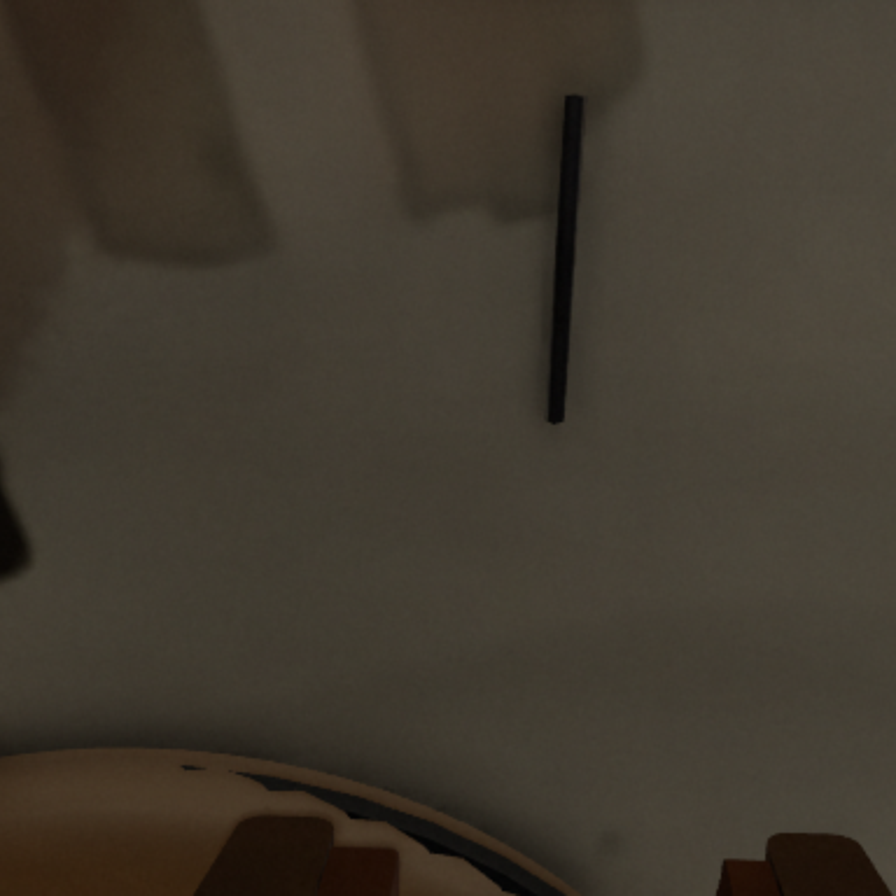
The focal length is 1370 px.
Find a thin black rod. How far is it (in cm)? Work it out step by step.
Position in the image: (554, 407)
Edges: (552, 424), (576, 93)
Span in the image = sqrt((576 - 552)^2 + (424 - 93)^2) = 332 px
Actual span: about 2.9 cm
Distance from the camera = focal length * actual span / span in the image = 1370 * 2.9 / 332 = 12.0 cm
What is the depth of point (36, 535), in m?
0.130
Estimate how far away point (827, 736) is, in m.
0.141
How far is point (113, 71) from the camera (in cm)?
11.2
